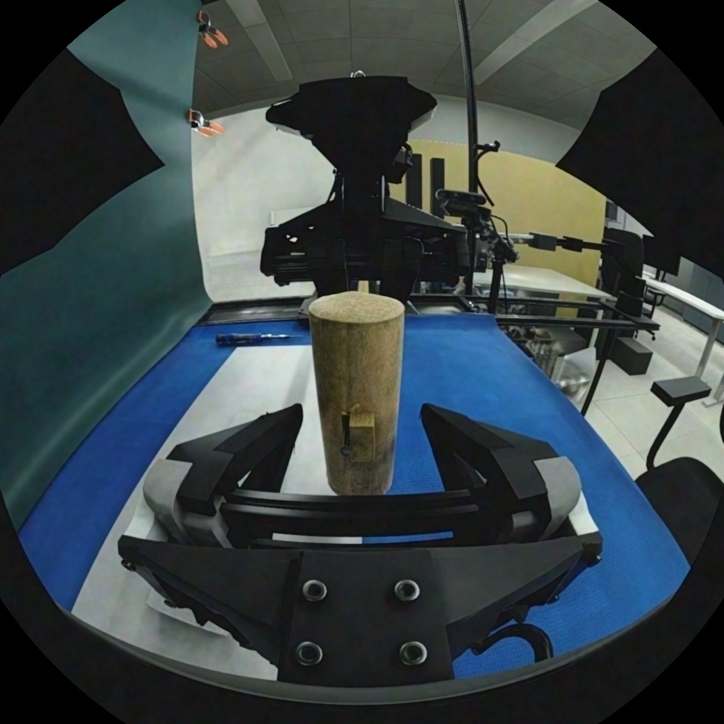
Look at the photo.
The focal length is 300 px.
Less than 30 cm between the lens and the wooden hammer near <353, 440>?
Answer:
yes
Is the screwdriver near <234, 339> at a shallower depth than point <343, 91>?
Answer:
no
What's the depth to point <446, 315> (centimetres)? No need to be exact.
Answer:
Point <446, 315> sits about 60 cm away.
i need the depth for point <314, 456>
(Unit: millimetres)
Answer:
270 mm, roughly.
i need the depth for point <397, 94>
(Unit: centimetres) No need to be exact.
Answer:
Point <397, 94> sits about 10 cm away.
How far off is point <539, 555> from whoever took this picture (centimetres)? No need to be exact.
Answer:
Roughly 5 cm.
